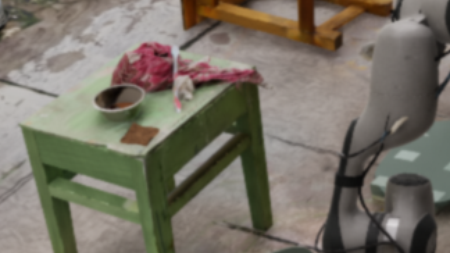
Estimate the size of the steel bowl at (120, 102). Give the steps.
True size ≈ 10.4 cm
Edges: (92, 103), (141, 103)
Size in the image = 141 − 92 = 49 px
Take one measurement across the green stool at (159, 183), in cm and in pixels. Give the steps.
True size ≈ 50.8 cm
Edges: (44, 215), (265, 155)
Size in the image = √((265 − 44)² + (215 − 155)²) = 229 px
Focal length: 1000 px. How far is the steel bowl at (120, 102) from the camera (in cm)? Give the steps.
Depth = focal length × true size / size in the image = 1000 × 10.4 / 49 = 212.2 cm
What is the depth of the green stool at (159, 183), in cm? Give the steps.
Depth = focal length × true size / size in the image = 1000 × 50.8 / 229 = 221.8 cm
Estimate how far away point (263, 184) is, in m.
2.294
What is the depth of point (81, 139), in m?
1.971
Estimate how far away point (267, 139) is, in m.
2.711
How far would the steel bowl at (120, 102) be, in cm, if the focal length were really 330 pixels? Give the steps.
Depth = focal length × true size / size in the image = 330 × 10.4 / 49 = 70.0 cm
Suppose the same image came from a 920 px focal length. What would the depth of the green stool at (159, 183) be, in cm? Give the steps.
Depth = focal length × true size / size in the image = 920 × 50.8 / 229 = 204.1 cm
